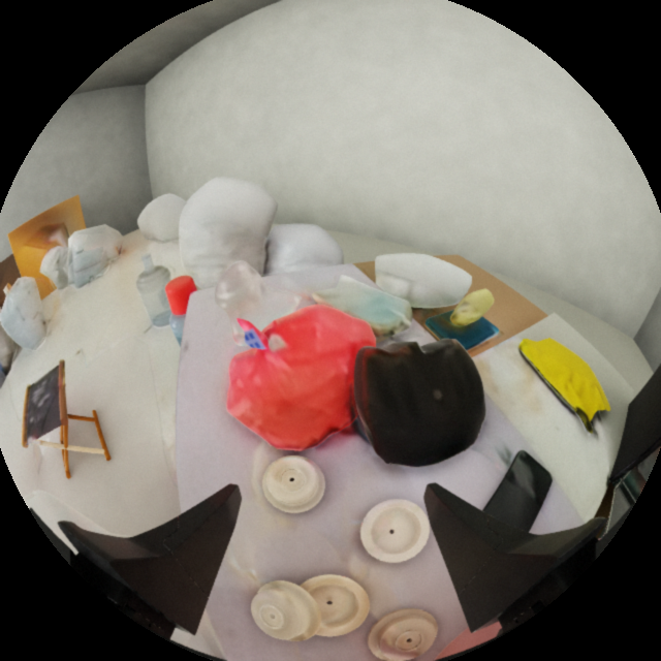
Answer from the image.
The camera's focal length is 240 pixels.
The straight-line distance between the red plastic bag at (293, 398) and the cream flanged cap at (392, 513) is 7 in.
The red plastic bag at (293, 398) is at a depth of 11 in.
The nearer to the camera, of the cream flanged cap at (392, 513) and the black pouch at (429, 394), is the cream flanged cap.
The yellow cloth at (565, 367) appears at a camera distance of 14 in.
